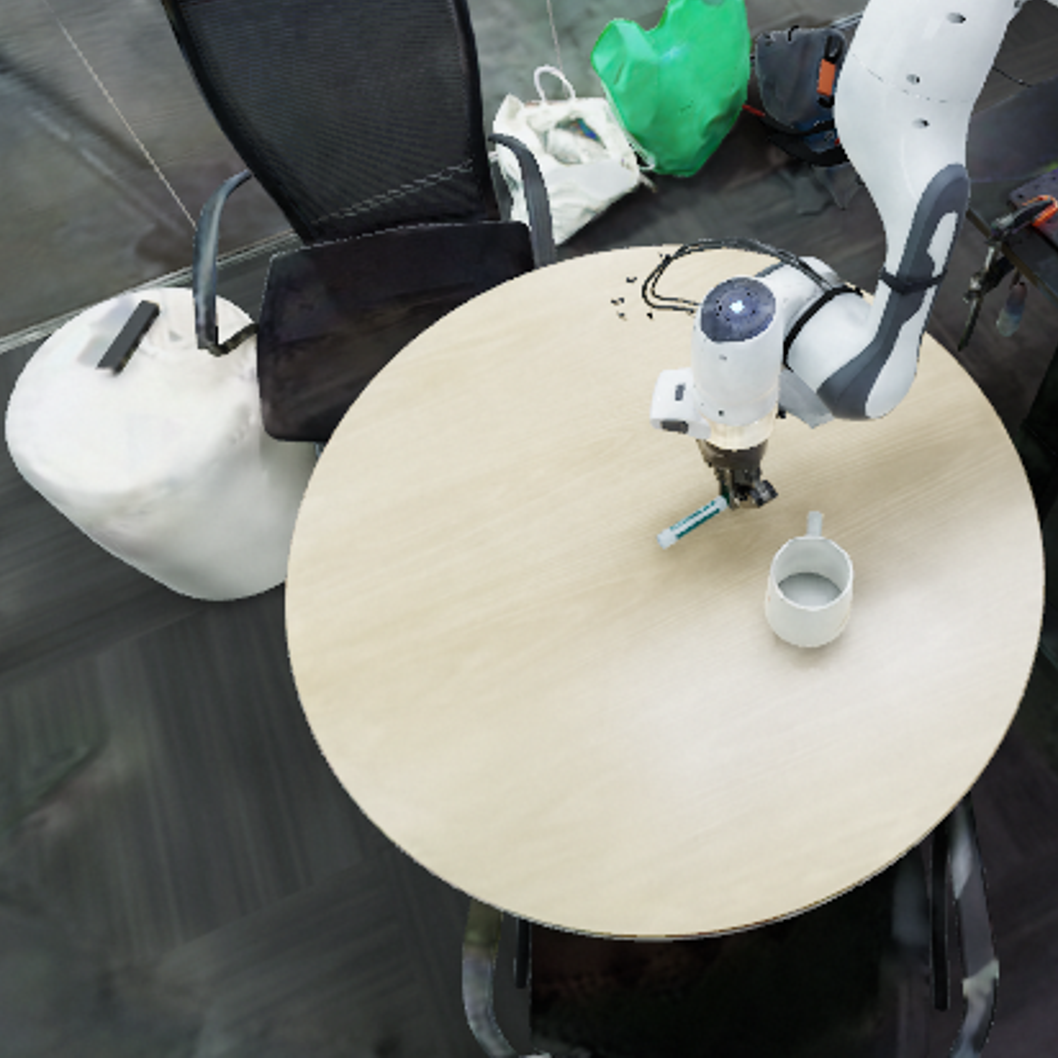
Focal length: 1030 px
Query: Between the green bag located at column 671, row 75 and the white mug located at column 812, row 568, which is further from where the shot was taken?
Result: The green bag.
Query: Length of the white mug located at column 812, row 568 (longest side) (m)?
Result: 0.15 metres.
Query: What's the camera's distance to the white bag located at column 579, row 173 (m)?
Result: 2.43 metres.
